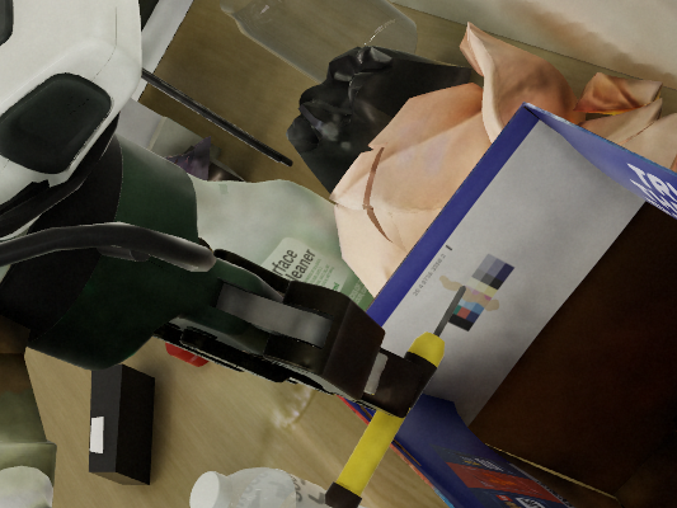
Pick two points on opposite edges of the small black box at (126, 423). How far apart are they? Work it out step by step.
Real size ≈ 6.3 cm
Edges: (90, 422), (152, 425)
Size in the image = sqrt((152 - 90)^2 + (425 - 422)^2) = 62 px
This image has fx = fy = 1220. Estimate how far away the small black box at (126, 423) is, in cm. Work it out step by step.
Depth = focal length * real size / size in the image = 1220 * 6.3 / 62 = 124.0 cm
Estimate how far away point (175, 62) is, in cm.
145.2
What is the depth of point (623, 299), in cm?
64.1
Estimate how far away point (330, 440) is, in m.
0.965
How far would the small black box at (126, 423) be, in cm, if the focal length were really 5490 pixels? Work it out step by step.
Depth = focal length * real size / size in the image = 5490 * 6.3 / 62 = 557.9 cm
